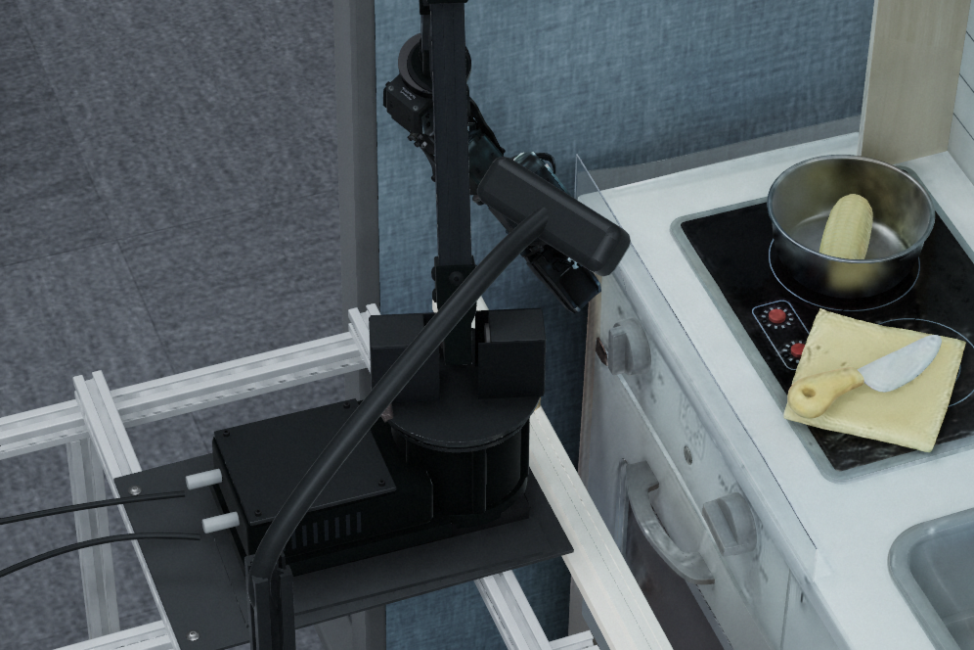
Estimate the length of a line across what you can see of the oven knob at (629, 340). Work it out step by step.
True span ≈ 4.2 cm
Opposite edges: (629, 317), (629, 375)
Span in pixels = 375 - 317 = 58 px
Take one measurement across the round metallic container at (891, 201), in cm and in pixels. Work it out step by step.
True span ≈ 11.3 cm
Opposite edges: (772, 226), (932, 226)
Span in pixels = 932 - 772 = 160 px
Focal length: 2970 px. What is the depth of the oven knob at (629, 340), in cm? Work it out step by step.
Depth = focal length * true span / span in pixels = 2970 * 4.2 / 58 = 215.1 cm
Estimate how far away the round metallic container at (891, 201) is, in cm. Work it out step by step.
Depth = focal length * true span / span in pixels = 2970 * 11.3 / 160 = 209.8 cm
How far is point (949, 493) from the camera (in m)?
1.95
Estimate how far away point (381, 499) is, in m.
1.84
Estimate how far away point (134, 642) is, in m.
1.85
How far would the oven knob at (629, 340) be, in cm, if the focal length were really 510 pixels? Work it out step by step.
Depth = focal length * true span / span in pixels = 510 * 4.2 / 58 = 36.9 cm
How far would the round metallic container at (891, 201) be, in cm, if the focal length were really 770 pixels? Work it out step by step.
Depth = focal length * true span / span in pixels = 770 * 11.3 / 160 = 54.4 cm
